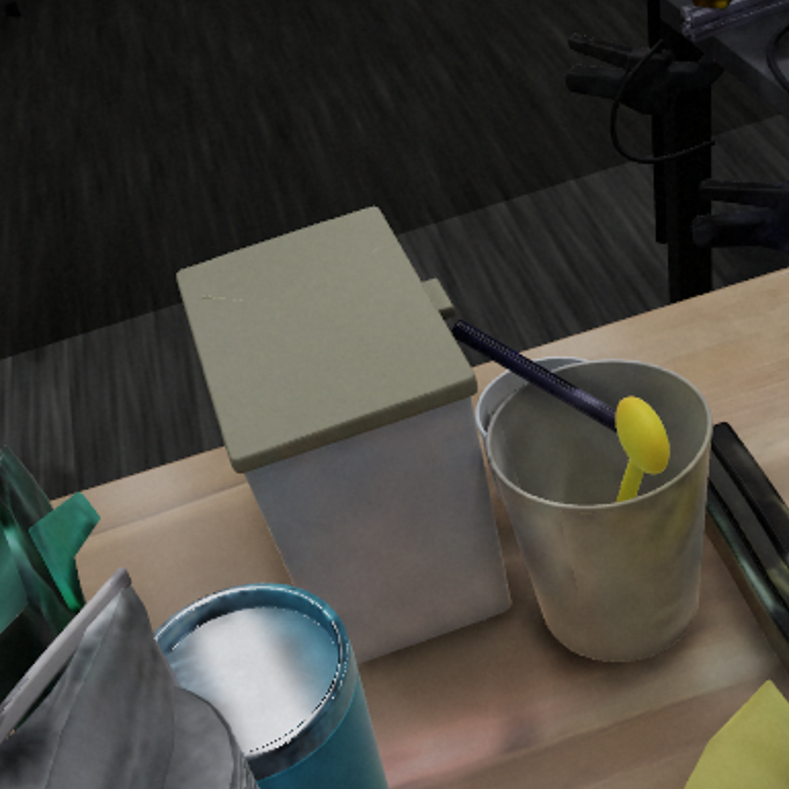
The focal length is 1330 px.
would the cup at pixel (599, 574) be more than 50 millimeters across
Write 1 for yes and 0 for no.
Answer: 1
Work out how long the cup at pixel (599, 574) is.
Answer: 143 millimeters
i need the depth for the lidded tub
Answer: 632 millimeters
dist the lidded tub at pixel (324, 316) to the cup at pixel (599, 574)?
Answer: 177 millimeters
